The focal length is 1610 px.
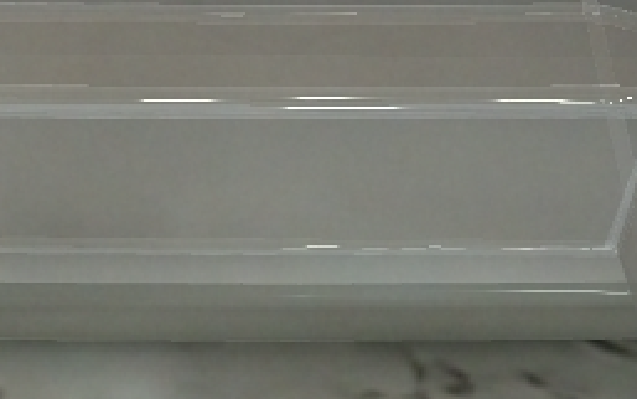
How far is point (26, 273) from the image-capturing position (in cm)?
13.7

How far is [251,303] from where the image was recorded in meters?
0.138

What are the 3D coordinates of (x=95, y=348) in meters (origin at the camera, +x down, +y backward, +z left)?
(0.013, -0.142, 0.020)

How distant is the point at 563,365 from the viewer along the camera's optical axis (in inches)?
5.72

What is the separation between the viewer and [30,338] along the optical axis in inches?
5.53

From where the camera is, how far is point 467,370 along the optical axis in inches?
5.67

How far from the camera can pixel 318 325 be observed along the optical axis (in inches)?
5.56

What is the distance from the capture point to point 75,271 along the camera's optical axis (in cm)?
13.8

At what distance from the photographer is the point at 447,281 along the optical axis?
14.0 centimetres

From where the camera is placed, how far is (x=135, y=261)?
139mm
